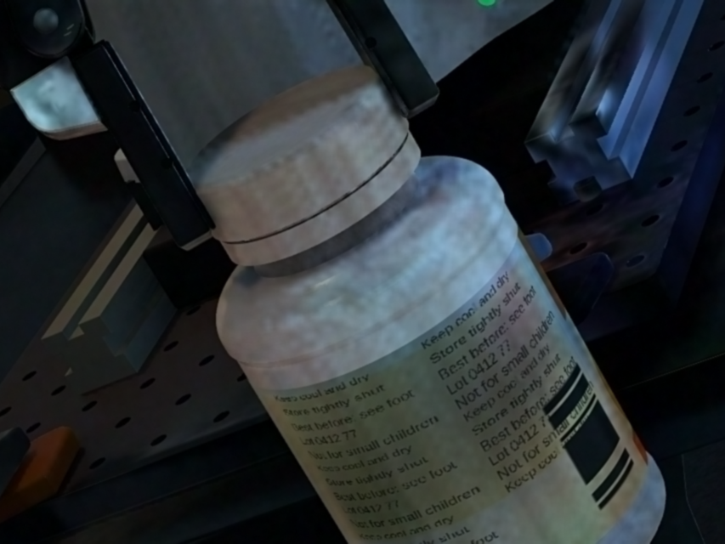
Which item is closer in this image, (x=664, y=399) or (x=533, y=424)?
(x=533, y=424)

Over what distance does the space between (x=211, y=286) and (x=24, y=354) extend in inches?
3.96

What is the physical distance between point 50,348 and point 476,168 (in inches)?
20.63

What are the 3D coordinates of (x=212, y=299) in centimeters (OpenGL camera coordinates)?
(-5.4, -1.0, -101.6)

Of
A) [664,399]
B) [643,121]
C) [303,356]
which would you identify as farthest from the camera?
[643,121]

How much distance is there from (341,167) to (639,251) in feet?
1.27

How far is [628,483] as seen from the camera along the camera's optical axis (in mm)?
493

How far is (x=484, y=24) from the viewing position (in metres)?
0.95

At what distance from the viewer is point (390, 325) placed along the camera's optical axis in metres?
0.47

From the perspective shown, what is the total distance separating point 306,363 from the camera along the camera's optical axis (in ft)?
1.55

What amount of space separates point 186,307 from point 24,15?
553 millimetres

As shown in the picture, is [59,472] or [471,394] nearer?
[471,394]

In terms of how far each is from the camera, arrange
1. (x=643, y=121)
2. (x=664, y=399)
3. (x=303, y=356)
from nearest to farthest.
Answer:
(x=303, y=356) → (x=664, y=399) → (x=643, y=121)

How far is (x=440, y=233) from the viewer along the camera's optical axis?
1.544 ft

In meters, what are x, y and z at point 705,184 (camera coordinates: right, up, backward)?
(0.107, 0.028, -0.885)

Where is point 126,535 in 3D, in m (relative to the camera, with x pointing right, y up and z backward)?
(-0.075, -0.084, -0.901)

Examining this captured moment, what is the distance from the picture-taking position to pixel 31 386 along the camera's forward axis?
103.9 cm

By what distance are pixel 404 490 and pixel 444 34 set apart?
47.7 centimetres

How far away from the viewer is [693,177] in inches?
34.56

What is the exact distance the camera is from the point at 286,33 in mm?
932

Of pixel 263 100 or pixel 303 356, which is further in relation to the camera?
pixel 263 100

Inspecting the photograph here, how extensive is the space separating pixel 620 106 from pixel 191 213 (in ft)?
1.52

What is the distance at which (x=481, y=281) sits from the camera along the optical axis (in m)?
0.47
